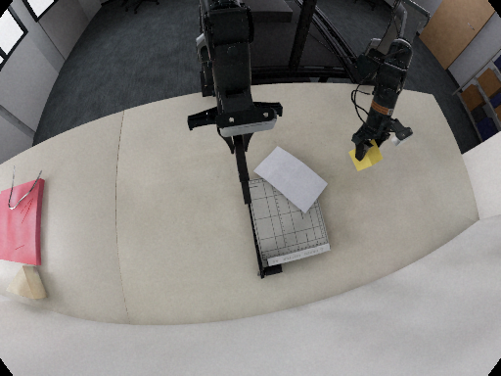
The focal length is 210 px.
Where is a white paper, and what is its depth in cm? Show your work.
Location: (288, 172)
Endpoints: (267, 157), (316, 198)
Size in pixels = √((316 − 267)² + (198 − 157)²) = 64 px
Real size ≈ 17.0 cm
Distance from the camera = focal length × real size / size in pixels = 210 × 17.0 / 64 = 55.8 cm
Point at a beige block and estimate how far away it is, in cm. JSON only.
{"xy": [37, 291], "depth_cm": 38.4}
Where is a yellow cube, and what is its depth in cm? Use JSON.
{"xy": [373, 157], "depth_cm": 47.6}
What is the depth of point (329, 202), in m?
0.555
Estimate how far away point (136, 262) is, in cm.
48.7
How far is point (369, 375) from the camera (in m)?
0.172
